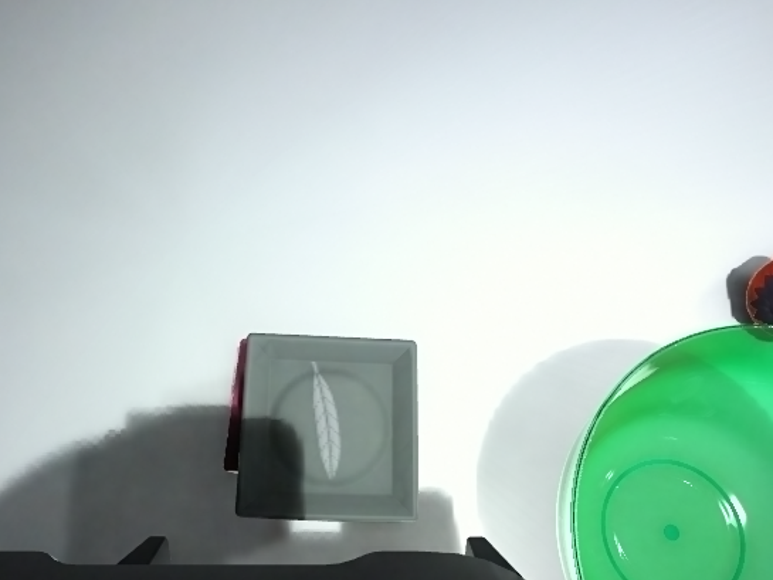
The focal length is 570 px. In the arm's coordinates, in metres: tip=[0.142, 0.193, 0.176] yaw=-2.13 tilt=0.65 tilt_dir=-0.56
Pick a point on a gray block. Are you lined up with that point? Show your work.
Gray block: at (299, 413)
Where the gripper would land, going straight down: (333, 525)
Offset right in the image ≈ -0.008 m
Offset up in the image ≈ 0.037 m
Image right, in the arm's axes = (cos(yaw), sin(yaw)) = (cos(-2.13), sin(-2.13)) = (-0.531, -0.848)
Image up, in the arm's axes = (-sin(yaw), cos(yaw)) = (0.848, -0.531)
Move = offset right × image right + offset up × image up = -0.008 × (-0.531, -0.848) + 0.037 × (0.848, -0.531) = (0.036, -0.013) m
Target = tip + move = (0.142, 0.193) + (0.036, -0.013) = (0.178, 0.180) m
Distance to move = √(0.036² + (-0.013)²) = 0.038 m
Lined up (within 0.02 m)? 0.038 ≥ 0.02, so no
